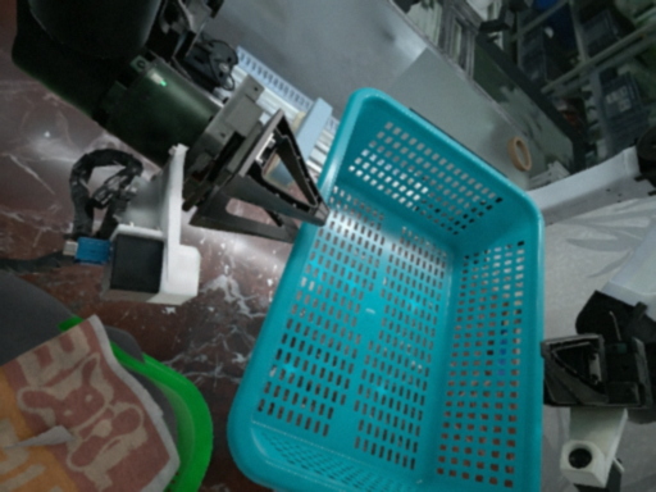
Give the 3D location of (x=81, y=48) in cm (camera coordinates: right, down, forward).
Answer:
(-12.4, -10.0, 21.3)

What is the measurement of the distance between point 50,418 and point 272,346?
0.617 ft

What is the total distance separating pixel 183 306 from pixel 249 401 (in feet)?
0.943

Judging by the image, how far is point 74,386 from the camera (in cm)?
33.2

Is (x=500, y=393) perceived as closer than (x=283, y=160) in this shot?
No

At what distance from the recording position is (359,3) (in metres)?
0.942

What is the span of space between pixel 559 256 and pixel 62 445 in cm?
102.3

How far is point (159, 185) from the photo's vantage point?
0.254 m

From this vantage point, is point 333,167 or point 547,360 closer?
point 333,167

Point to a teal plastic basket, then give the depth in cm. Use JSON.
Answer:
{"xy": [282, 464], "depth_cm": 25.3}

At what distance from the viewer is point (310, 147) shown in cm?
63.6

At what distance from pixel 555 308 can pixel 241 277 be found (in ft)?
2.439

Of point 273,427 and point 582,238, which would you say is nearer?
point 273,427

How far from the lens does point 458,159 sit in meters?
0.448

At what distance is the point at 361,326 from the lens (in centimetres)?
43.3

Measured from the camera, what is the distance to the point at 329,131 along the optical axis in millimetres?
756

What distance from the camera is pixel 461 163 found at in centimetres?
45.1

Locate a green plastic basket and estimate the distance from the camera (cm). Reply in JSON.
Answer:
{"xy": [201, 447], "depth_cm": 38.1}

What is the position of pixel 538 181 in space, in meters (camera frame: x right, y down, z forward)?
(0.687, -0.211, 1.376)
